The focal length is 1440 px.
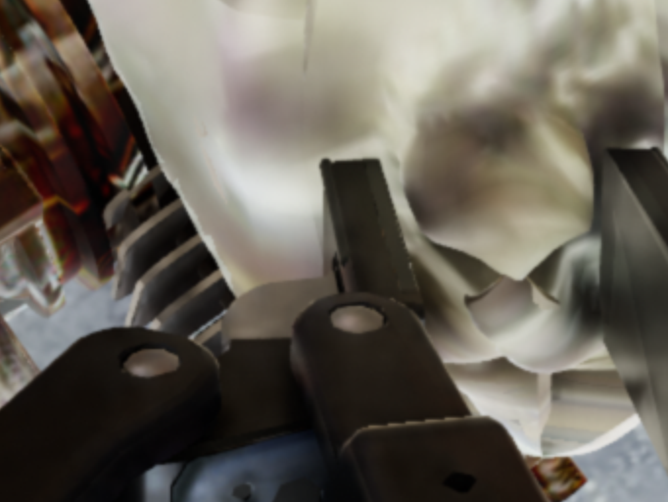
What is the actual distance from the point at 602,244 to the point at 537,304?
1.6cm

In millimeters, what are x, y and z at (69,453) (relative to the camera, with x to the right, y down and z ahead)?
(-20, 15, 109)

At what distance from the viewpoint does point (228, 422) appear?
12.4 cm

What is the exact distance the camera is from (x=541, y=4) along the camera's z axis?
0.544ft

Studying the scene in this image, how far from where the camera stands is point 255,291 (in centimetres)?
14.4

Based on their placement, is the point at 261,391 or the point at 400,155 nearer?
the point at 261,391

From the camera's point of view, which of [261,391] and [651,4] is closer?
[261,391]

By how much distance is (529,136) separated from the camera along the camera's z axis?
16.5 cm

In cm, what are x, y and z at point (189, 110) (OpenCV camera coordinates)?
(-1.8, -1.7, 17.9)

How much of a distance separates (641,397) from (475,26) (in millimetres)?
45

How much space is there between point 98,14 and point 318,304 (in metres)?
0.07

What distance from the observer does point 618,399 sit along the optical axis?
19.9cm

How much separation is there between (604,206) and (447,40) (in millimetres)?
27

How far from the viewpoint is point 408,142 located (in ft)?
0.54

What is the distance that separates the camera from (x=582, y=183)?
16.3 cm

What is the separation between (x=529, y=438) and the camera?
189 millimetres

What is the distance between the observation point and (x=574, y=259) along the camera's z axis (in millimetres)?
172

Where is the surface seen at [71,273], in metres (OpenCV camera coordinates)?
(-0.055, 0.005, 0.302)
